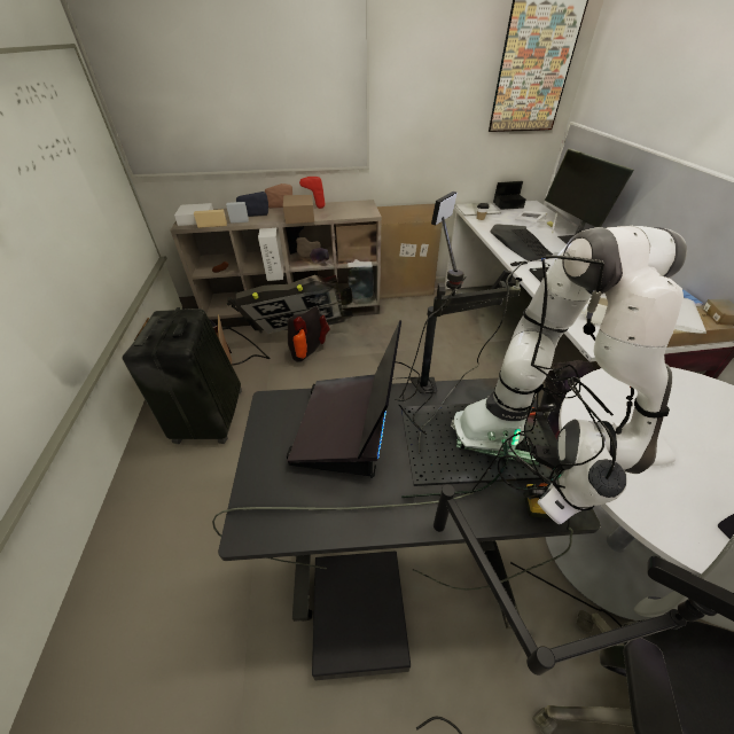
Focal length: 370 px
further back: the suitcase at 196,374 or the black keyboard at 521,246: The black keyboard
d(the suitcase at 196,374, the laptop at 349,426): 3.6 feet
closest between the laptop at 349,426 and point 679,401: The laptop at 349,426
